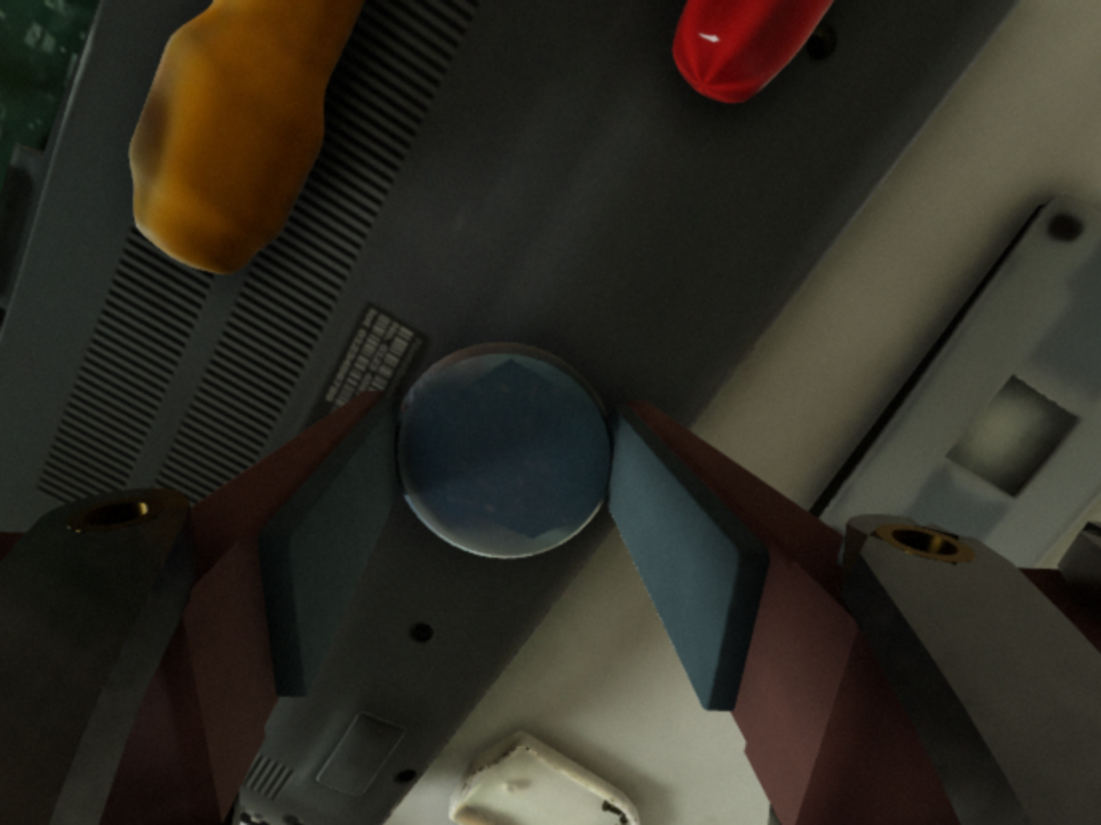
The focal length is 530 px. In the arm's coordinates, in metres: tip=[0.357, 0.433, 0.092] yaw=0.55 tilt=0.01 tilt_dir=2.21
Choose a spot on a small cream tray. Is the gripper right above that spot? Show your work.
Small cream tray: pixel (528, 795)
Spot straight below the gripper: (502, 425)
Error right in the image ≈ 0.017 m
Error up in the image ≈ -0.145 m
Image right, in the arm's axes = (cos(yaw), sin(yaw)) = (cos(0.55), sin(0.55)) = (0.853, 0.523)
Image up, in the arm's axes = (-sin(yaw), cos(yaw)) = (-0.523, 0.853)
Move = error right × image right + error up × image up = 0.017 × (0.853, 0.523) + (-0.145) × (-0.523, 0.853) = (0.090, -0.115) m
Target = tip + move = (0.357, 0.433) + (0.090, -0.115) = (0.447, 0.318) m
Length of the move = √(0.090² + (-0.115)²) = 0.146 m
Lined up (within 0.02 m)? 0.146 ≥ 0.02, so no
